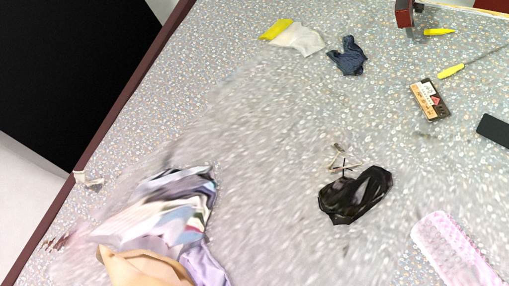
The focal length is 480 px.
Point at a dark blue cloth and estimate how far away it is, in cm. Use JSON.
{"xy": [352, 66], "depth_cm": 170.2}
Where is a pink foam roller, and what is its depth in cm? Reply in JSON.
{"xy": [443, 257], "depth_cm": 123.9}
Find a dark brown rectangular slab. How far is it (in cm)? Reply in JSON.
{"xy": [433, 99], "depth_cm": 155.9}
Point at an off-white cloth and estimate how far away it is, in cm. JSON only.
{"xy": [306, 46], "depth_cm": 178.5}
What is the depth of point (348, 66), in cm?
170.6
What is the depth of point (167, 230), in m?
1.543
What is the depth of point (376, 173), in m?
1.488
